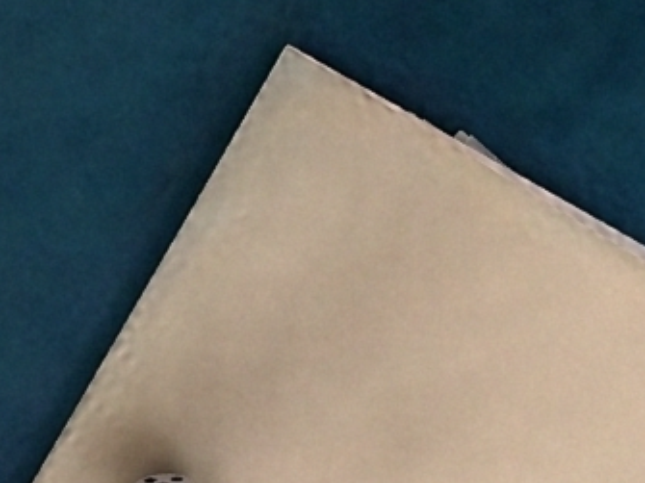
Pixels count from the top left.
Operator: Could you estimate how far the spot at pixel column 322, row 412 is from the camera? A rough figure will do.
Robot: about 0.25 metres
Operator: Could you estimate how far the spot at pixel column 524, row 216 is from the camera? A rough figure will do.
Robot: about 0.25 metres
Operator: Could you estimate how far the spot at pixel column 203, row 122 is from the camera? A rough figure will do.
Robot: about 0.24 metres
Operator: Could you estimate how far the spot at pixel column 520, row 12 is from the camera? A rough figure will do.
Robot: about 0.25 metres
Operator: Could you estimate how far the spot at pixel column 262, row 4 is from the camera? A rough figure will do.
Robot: about 0.24 metres
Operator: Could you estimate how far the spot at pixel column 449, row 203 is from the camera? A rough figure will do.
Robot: about 0.25 metres
